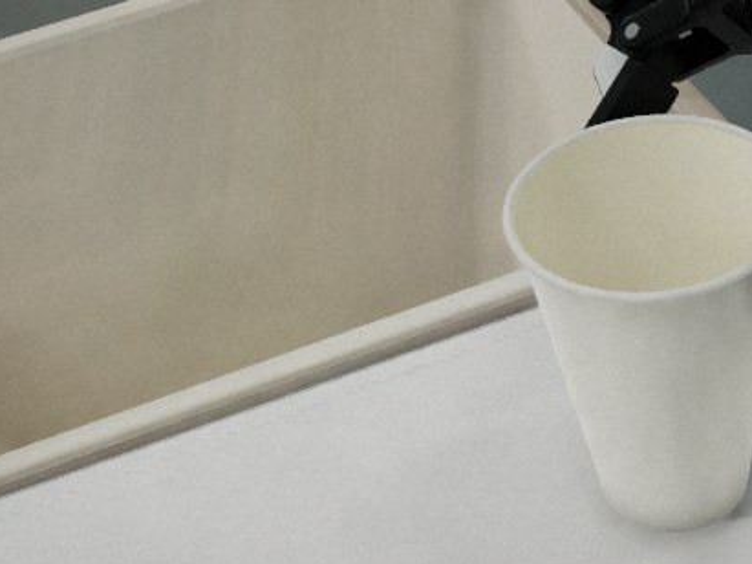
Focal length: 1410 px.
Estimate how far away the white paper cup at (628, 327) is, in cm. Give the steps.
Physical size ≈ 10.9 cm
Edge pixels: (599, 477), (670, 115)
Size in the image = √((670 - 599)² + (477 - 115)²) = 369 px
Depth = focal length · physical size / size in the image = 1410 · 10.9 / 369 = 41.7 cm
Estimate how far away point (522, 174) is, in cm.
39.0
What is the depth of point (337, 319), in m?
0.883
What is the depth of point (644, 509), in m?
0.426
